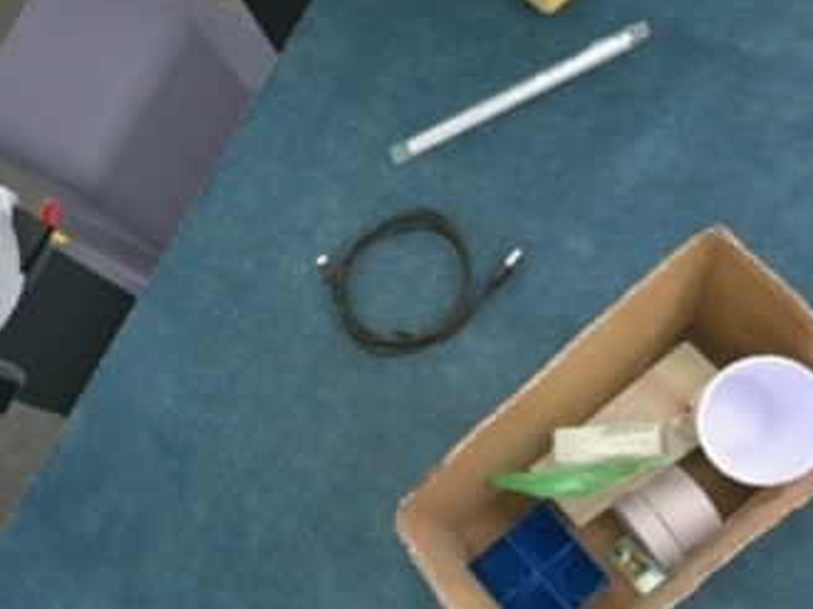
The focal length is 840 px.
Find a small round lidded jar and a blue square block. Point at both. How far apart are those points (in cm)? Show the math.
Small round lidded jar: pixel (682, 496), depth ≈ 51.3 cm
Blue square block: pixel (519, 578), depth ≈ 57.4 cm
Difference in the image plane ≈ 11.3 cm
Depth difference = 57.4 − 51.3 = 6.1 cm
Distance = √(difference in the image plane² + depth difference²) = √(11.3² + 6.1²) = 12.8 cm
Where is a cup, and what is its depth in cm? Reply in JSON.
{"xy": [747, 429], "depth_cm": 53.5}
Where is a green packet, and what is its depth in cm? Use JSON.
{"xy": [571, 476], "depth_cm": 47.7}
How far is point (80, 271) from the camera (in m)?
0.767
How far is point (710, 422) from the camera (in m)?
0.537
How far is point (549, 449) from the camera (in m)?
0.586
